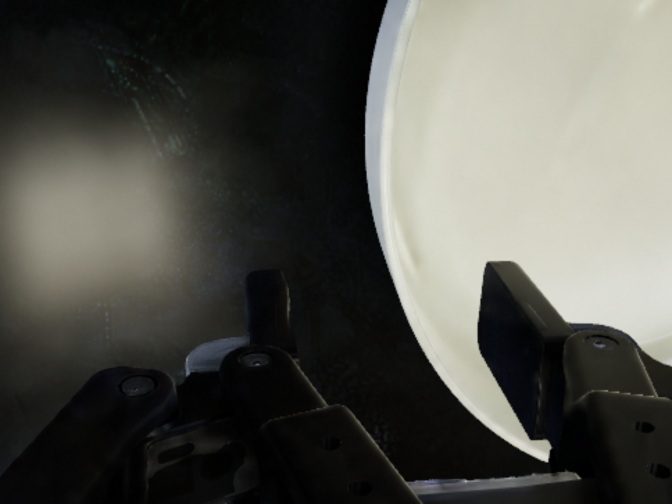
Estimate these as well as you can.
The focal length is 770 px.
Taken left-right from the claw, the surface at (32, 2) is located 93mm left.
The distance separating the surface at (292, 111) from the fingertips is 127mm.
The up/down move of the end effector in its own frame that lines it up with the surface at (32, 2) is 58mm up.
